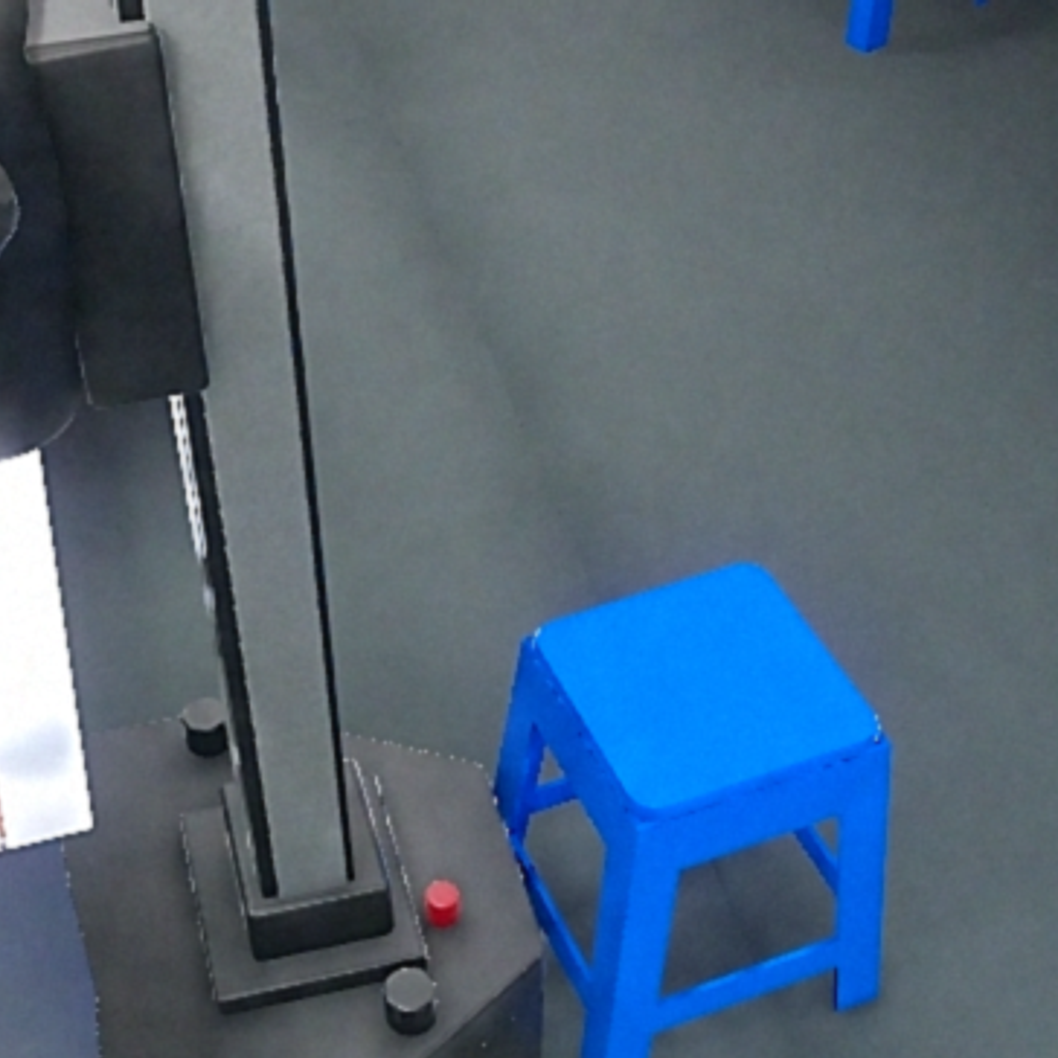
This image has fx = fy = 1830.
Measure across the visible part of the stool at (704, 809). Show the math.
Actual span ≈ 46.9 cm
Edge pixels: (635, 596), (764, 990)
Span in the image = sqrt((764 - 635)^2 + (990 - 596)^2) = 415 px
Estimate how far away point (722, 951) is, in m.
2.211
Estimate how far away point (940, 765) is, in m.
2.385
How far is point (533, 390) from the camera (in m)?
2.938
